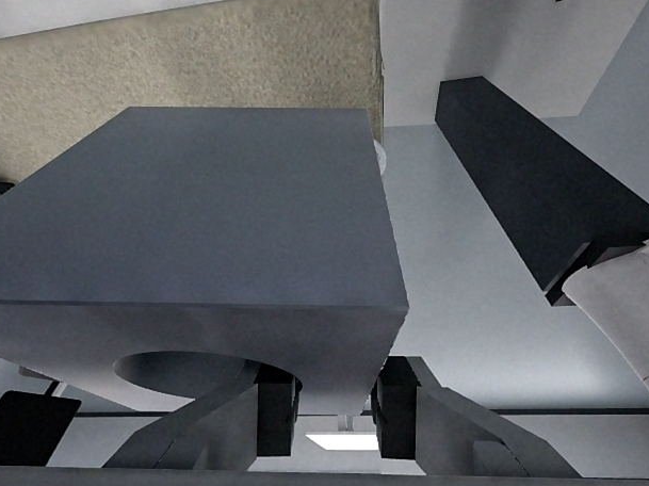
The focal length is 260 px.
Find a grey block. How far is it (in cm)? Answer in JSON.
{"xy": [225, 270], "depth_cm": 4.6}
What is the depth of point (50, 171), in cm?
6.7
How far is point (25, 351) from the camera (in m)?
0.057
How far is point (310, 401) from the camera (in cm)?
8.7
